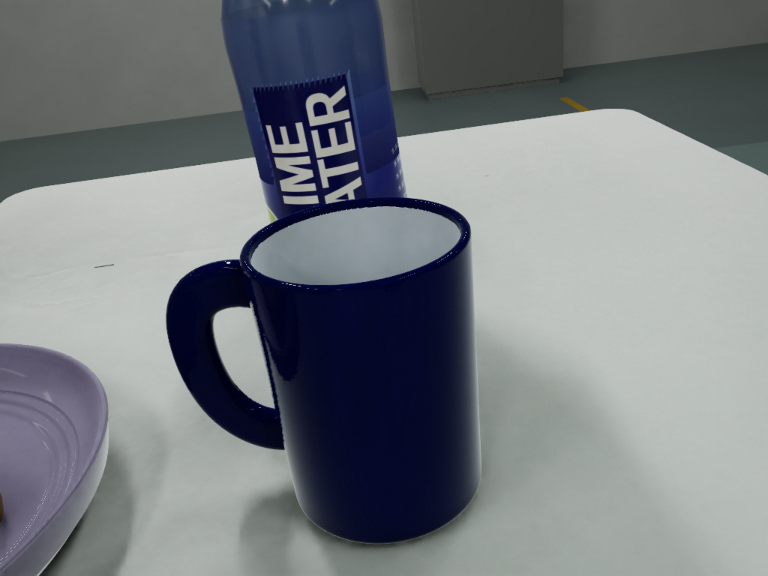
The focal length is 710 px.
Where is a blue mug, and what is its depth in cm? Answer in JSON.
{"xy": [348, 285], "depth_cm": 18.6}
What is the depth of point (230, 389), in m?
0.252
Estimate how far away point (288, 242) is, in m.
0.241
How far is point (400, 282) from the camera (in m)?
0.188
